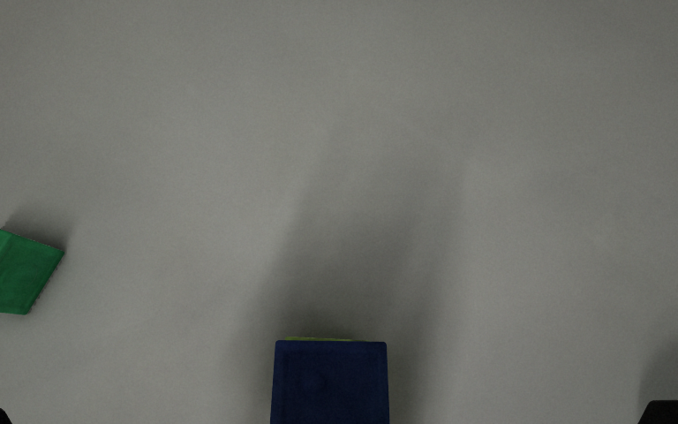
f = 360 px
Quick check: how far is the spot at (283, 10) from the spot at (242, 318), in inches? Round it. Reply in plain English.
A string stretched from the spot at (283, 10) to the spot at (242, 318) would measure 13 in.
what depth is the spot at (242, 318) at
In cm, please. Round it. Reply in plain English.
The range from the camera to the spot at (242, 318) is 28 cm.
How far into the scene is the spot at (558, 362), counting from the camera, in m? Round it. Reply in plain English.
The camera sees the spot at (558, 362) at a depth of 0.27 m.
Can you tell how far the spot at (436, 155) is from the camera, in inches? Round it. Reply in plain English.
The spot at (436, 155) lies at roughly 13 in from the camera.
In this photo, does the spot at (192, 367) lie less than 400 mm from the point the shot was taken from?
Yep
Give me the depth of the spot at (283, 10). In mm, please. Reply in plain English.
The depth of the spot at (283, 10) is 399 mm.
